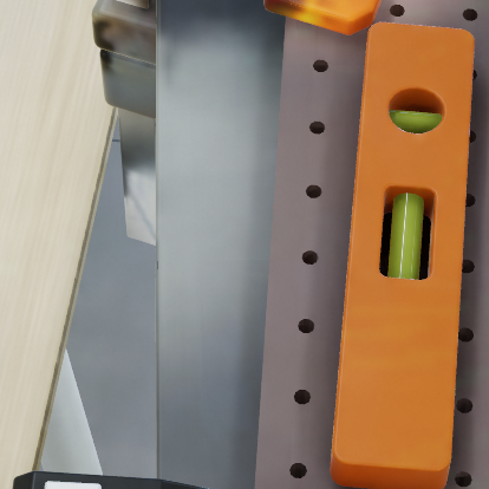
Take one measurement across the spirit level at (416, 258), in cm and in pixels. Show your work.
Physical size ≈ 3.6 cm
Edges: (348, 252), (461, 262)
Size in the image = √((461 − 348)² + (262 − 252)²) = 113 px
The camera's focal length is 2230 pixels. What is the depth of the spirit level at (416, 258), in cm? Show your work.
Depth = focal length × physical size ÷ size in the image = 2230 × 3.6 ÷ 113 = 71.0 cm
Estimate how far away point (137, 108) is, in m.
0.850
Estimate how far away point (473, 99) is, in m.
0.758
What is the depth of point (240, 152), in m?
0.758
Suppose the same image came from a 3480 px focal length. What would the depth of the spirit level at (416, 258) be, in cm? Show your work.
Depth = focal length × physical size ÷ size in the image = 3480 × 3.6 ÷ 113 = 110.9 cm
